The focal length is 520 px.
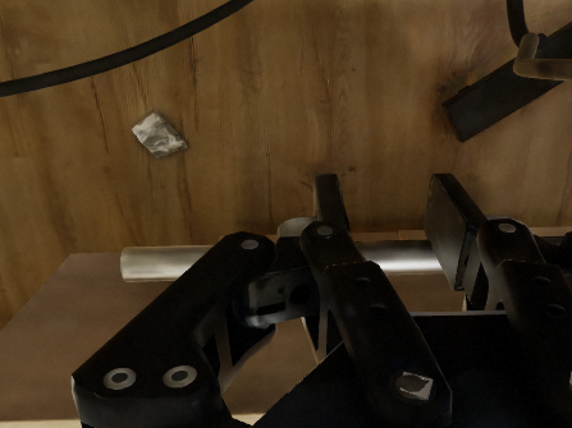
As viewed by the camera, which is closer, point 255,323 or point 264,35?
point 255,323

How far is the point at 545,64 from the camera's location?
0.357m

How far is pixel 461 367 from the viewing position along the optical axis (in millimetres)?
87

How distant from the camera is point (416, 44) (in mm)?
865

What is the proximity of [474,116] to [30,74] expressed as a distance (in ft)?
2.368

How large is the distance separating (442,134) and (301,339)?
0.806m

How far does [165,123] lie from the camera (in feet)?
2.931

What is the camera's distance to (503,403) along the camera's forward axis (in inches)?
3.10

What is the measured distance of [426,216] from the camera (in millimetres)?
173

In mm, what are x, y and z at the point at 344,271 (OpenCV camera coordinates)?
(12, 12, 102)

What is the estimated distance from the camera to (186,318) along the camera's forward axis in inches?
3.75

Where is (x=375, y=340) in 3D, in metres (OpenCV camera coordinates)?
(0.015, 0.021, 0.083)

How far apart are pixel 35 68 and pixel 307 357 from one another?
2.820 feet

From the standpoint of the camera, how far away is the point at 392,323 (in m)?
0.087

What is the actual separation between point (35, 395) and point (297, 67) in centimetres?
78.6
